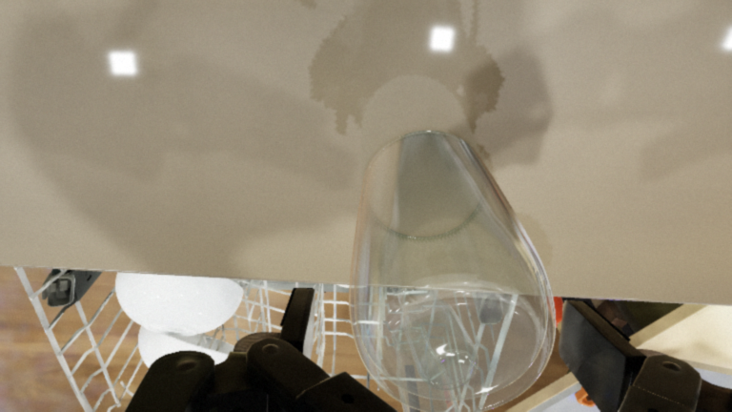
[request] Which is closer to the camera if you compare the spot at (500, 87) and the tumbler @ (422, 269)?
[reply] the tumbler @ (422, 269)
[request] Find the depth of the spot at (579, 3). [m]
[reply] 0.194 m
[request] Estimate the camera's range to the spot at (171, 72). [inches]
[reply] 8.4 in
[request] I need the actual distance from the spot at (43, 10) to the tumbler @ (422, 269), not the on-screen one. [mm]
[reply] 203 mm
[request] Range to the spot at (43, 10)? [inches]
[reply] 7.9 in
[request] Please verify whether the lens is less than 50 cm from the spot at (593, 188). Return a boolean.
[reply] true
